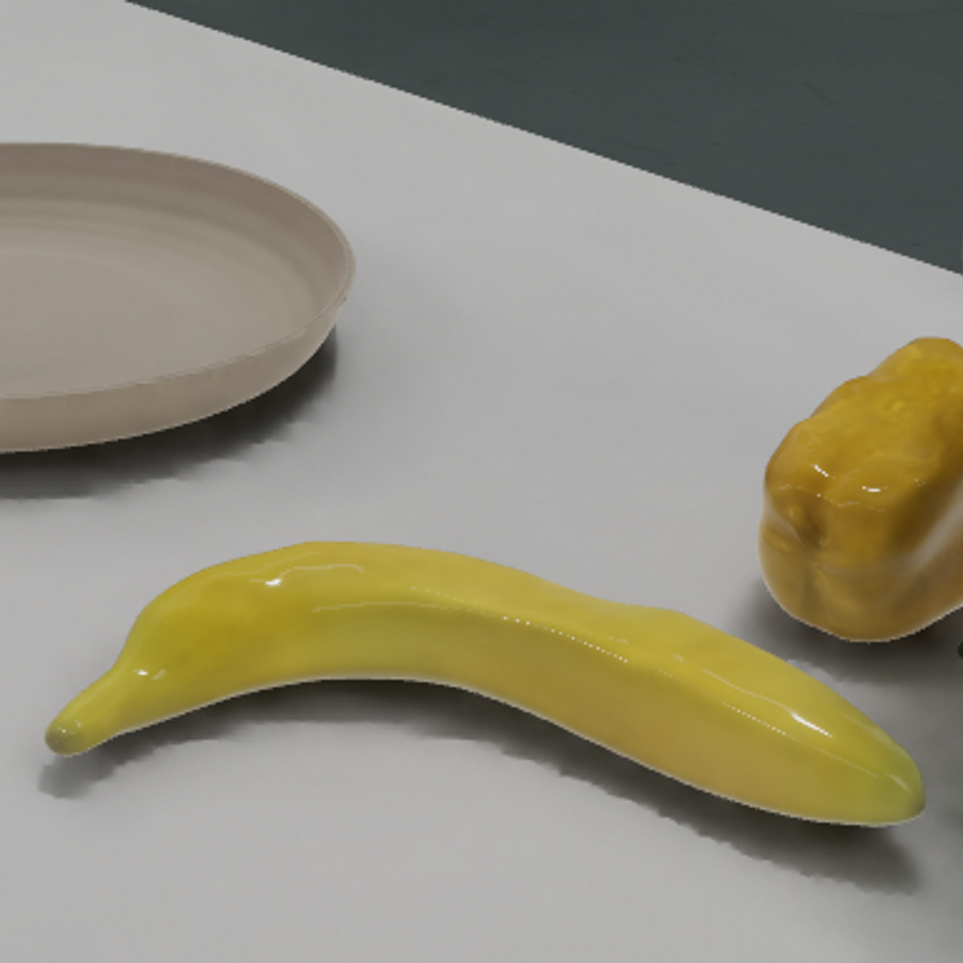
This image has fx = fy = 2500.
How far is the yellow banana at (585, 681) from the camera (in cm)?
57.8
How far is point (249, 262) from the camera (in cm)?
84.3
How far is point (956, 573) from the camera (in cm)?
64.9
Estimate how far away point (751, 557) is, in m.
0.69
